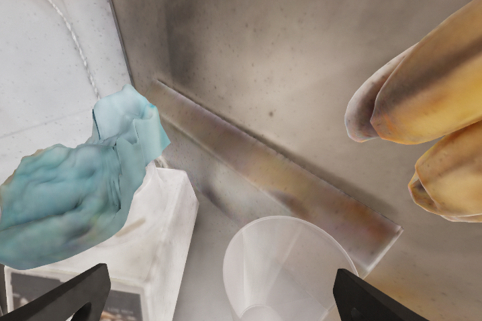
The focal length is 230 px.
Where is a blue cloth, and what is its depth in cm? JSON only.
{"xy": [45, 187], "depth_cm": 17.0}
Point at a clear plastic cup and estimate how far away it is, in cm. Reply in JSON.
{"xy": [280, 273], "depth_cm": 24.3}
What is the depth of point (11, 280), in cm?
21.7
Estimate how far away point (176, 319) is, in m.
0.284
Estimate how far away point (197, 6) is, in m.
0.277
